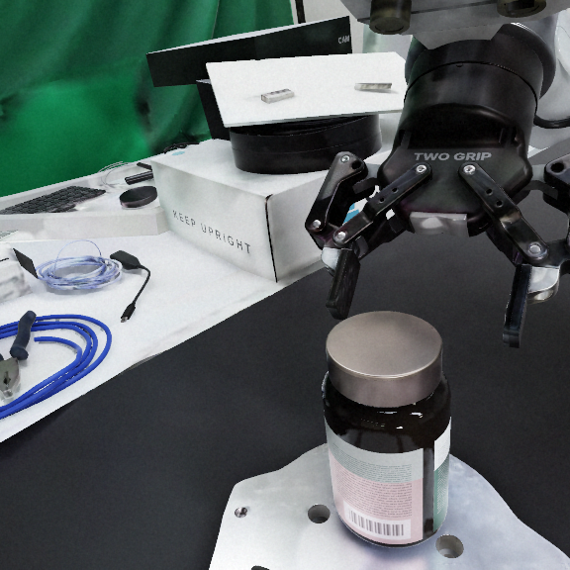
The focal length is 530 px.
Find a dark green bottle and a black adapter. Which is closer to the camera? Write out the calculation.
Dark green bottle: at (378, 474), depth ≈ 25.7 cm
Black adapter: at (132, 261), depth ≈ 77.5 cm
Compare the depths: 25.7 < 77.5
Closer to the camera: dark green bottle
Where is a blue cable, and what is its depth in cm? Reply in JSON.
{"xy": [57, 386], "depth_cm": 53.4}
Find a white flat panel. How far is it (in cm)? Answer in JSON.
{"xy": [374, 91], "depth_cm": 69.7}
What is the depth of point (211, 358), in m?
0.505
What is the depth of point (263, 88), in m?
0.705
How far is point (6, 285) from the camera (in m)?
0.752
